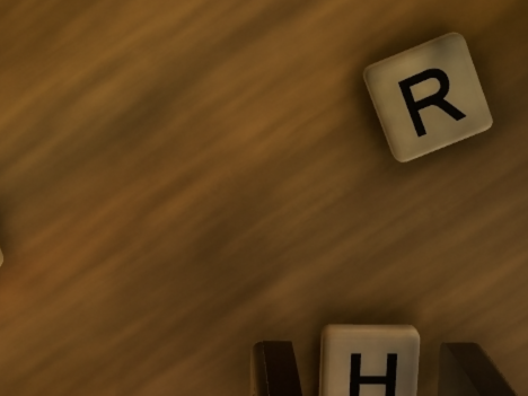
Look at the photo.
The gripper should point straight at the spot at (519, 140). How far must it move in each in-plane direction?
The in-plane displacement between the gripper axis and the spot at (519, 140) amounts to 30 mm to the right and 46 mm up.
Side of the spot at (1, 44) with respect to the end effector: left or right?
To grasp the spot at (1, 44), the jaws have to slide left.
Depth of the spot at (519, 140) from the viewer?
Measured from the camera, the spot at (519, 140) is 165 mm away.
